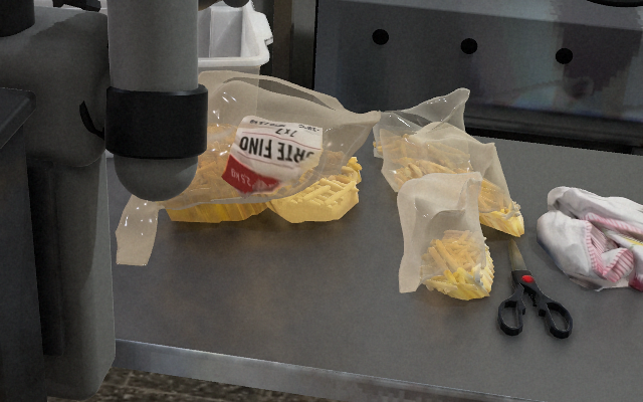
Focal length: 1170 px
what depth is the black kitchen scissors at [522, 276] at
The black kitchen scissors at [522, 276] sit 4.9 ft from the camera.

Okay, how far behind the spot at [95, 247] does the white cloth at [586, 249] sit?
With the spot at [95, 247] set to zero depth, the white cloth at [586, 249] sits at 1.1 ft.

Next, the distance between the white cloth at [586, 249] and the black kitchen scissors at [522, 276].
Between the white cloth at [586, 249] and the black kitchen scissors at [522, 276], the distance is 0.3 ft.

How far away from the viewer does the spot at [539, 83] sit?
The depth at the spot at [539, 83] is 8.2 ft.

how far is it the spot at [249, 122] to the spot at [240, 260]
The spot at [249, 122] and the spot at [240, 260] sit about 0.6 ft from each other.

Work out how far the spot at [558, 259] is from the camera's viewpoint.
From where the picture was taken, the spot at [558, 259] is about 5.1 ft away.

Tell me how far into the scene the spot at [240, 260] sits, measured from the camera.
Measured from the camera, the spot at [240, 260] is 5.0 ft away.

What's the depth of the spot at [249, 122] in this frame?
Measured from the camera, the spot at [249, 122] is 5.1 ft away.

